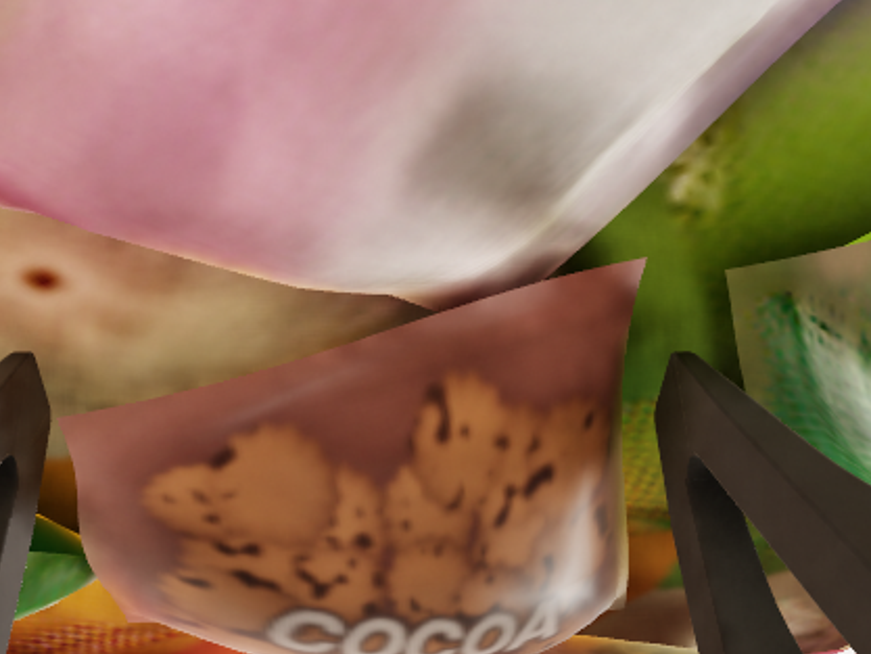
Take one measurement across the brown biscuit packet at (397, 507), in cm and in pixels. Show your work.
Actual size ≈ 7.4 cm
Endpoints: (106, 590), (622, 444)
Size in the image = √((622 - 106)² + (590 - 444)²) = 536 px
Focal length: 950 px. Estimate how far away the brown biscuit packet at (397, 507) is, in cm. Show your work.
Distance from the camera = focal length × actual size / size in the image = 950 × 7.4 / 536 = 13.1 cm
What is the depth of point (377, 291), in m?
0.11
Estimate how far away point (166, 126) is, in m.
0.09
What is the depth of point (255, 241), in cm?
10.0
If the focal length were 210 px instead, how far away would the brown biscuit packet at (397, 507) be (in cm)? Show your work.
Distance from the camera = focal length × actual size / size in the image = 210 × 7.4 / 536 = 2.9 cm
